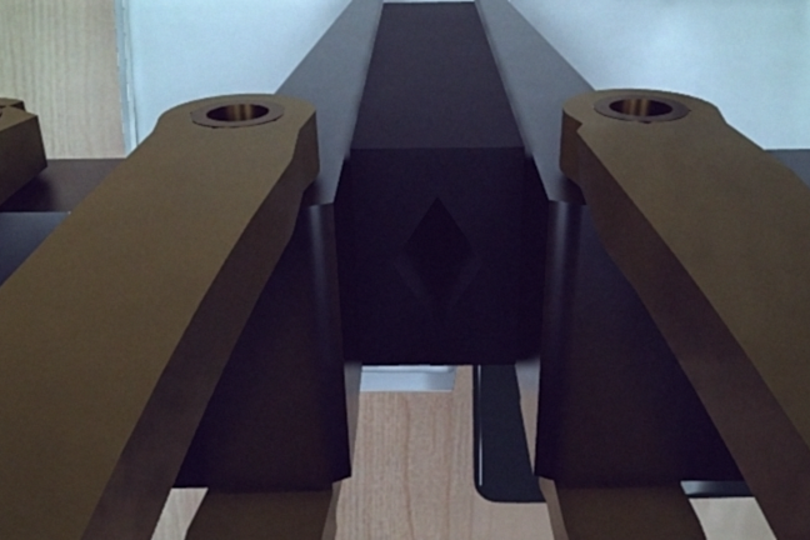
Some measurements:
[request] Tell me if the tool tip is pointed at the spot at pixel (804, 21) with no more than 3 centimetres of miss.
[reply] no
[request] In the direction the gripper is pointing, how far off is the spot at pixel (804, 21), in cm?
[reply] 0.6 centimetres from the fingertips.
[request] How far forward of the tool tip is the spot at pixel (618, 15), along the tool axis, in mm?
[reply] Roughly 7 millimetres ahead of the tips.
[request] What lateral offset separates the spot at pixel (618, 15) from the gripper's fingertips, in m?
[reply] Around 0.029 metres to the right.
